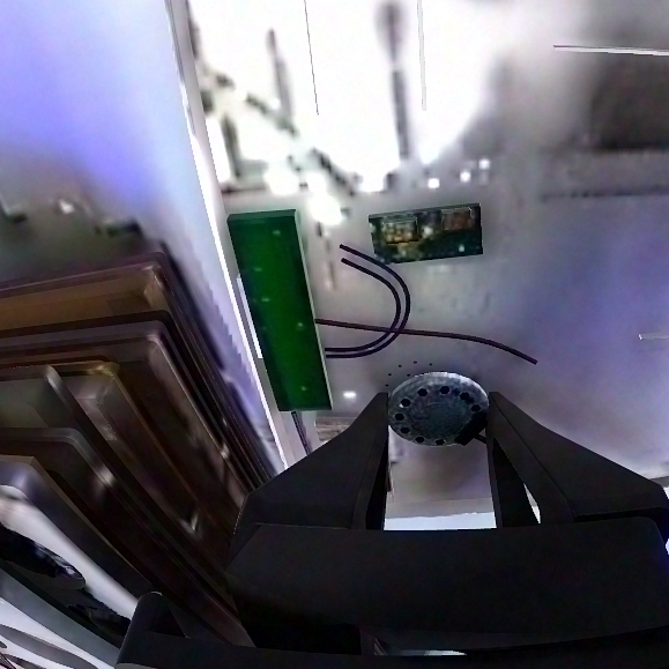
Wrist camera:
How far off is the grey round speaker at (416, 404) from whoever took this picture? Round it. Answer: Approximately 16 cm
Need depth of point (341, 77) from the camera. Round it. Answer: Approximately 11 cm
I'm trying to figure out if point (452, 64) or point (621, 622) is closer to the camera. Which? Answer: Point (621, 622)
Give me the direct distance from the grey round speaker at (416, 404) to point (571, 5). Round it. Answer: Approximately 11 cm
Estimate how far point (536, 6) lies from point (515, 221) in the physical scene. Round it. Answer: Approximately 5 cm
Next, the distance between point (341, 77) and point (621, 622). Round it. Answer: Approximately 11 cm
Estimate the distance that separates point (57, 253) and point (452, 64). Round it. Answer: Approximately 13 cm
What distance separates point (536, 6) from the camera? Round it. Answer: Approximately 10 cm
